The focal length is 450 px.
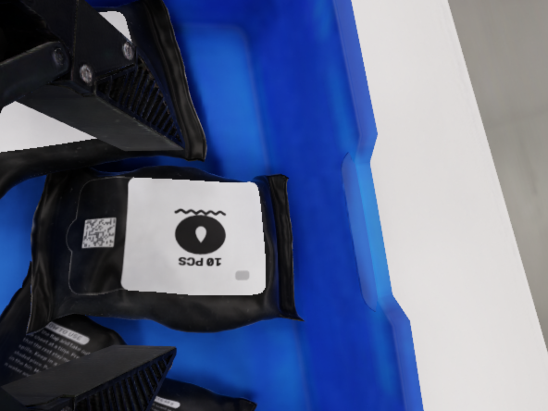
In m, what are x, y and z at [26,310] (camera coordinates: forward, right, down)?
(0.220, -0.112, 0.048)

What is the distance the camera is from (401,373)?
20.2 cm

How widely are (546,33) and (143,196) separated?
180.6 centimetres

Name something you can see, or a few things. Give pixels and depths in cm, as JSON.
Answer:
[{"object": "black packet", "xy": [90, 222], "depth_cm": 20.8}]

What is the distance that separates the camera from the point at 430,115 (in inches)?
12.77

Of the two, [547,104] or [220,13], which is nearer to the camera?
[220,13]

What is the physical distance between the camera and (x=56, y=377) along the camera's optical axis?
0.460 feet

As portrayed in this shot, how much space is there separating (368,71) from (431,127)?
2.54 inches

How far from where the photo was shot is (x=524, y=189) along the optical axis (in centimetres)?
141.7

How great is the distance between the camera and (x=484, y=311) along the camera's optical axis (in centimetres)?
32.5

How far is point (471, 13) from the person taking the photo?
140.0 centimetres

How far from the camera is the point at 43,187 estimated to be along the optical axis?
0.221 metres

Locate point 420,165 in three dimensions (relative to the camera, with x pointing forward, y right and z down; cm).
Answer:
(31.6, 10.8, -3.0)

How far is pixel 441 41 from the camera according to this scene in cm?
33.5

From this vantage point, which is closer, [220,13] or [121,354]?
[121,354]

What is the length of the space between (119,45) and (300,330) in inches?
7.27

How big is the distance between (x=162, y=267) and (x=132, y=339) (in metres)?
0.054
